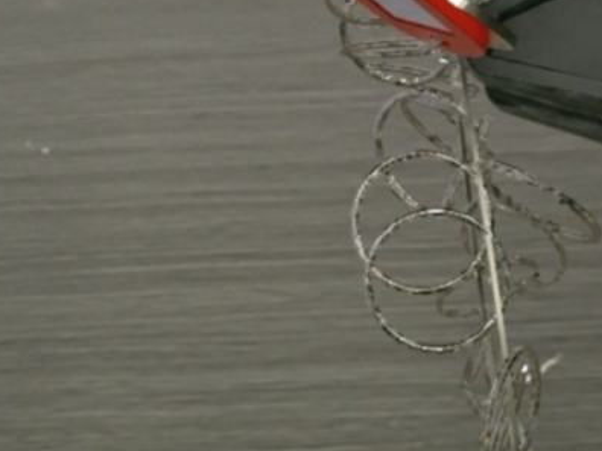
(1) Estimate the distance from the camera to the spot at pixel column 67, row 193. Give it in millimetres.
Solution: 766
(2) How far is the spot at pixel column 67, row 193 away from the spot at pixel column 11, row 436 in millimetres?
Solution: 96
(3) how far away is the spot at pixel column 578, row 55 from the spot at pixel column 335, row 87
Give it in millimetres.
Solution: 365
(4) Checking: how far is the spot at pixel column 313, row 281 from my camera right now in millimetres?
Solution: 724
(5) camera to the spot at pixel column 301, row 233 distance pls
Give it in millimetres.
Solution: 739
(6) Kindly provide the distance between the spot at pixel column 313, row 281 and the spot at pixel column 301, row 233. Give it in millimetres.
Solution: 21
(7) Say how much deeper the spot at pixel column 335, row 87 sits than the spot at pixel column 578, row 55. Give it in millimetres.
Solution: 363
